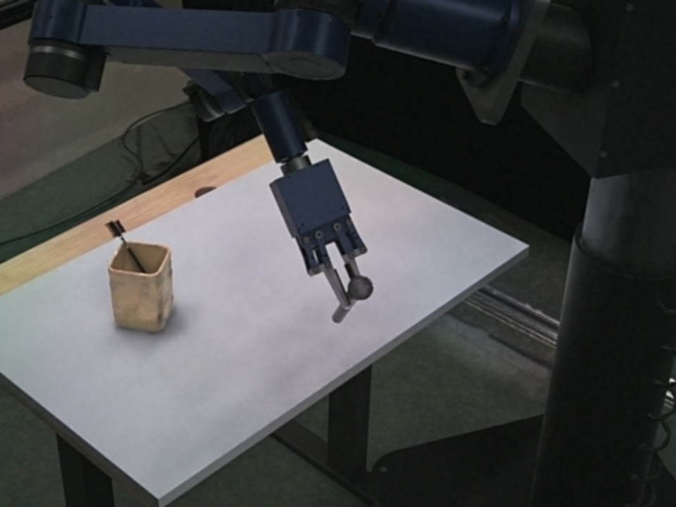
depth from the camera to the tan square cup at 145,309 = 1.88 metres
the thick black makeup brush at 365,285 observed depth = 1.67 metres
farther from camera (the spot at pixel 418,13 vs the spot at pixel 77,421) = the spot at pixel 77,421
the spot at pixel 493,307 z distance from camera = 3.06 metres
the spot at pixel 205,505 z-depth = 2.54 metres
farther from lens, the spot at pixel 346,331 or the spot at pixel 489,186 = the spot at pixel 489,186
